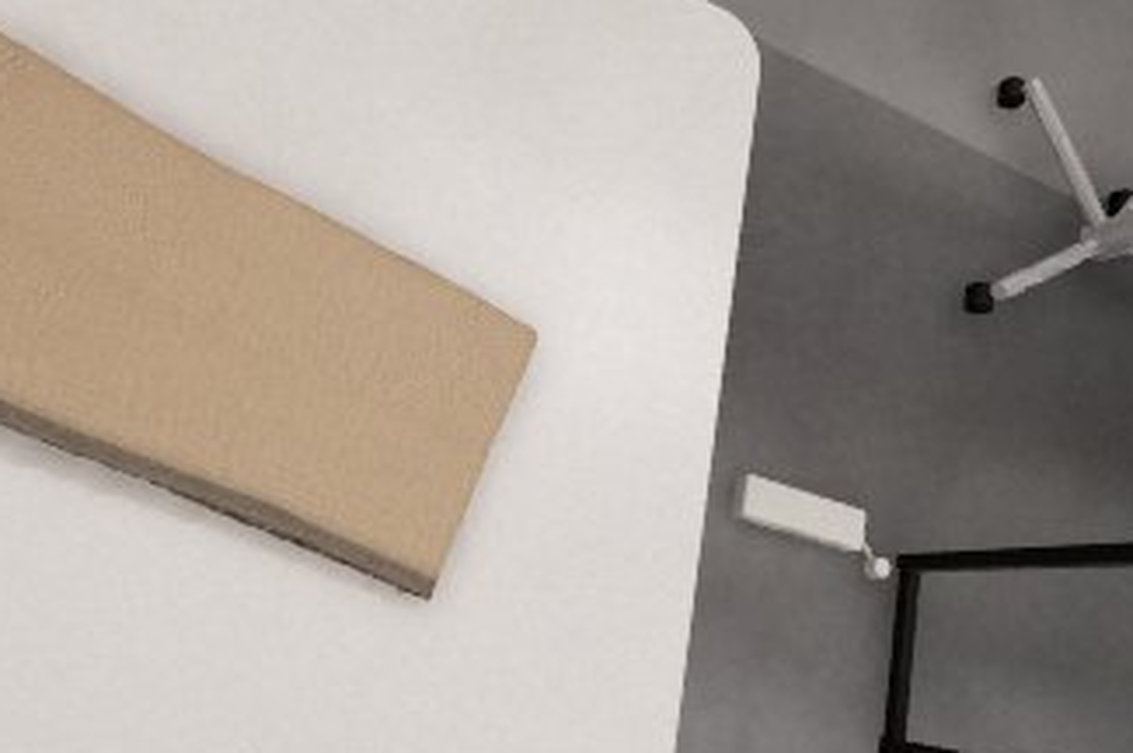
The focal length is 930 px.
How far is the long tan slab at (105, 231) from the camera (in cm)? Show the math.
True size ≈ 16.5 cm
Opposite edges: (7, 428), (158, 126)
Apparent size = sqrt((158 - 7)^2 + (428 - 126)^2) = 338 px
Depth = focal length * true size / apparent size = 930 * 16.5 / 338 = 45.4 cm
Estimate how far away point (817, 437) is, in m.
1.626
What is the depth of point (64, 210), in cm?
44.9
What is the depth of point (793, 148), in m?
1.743
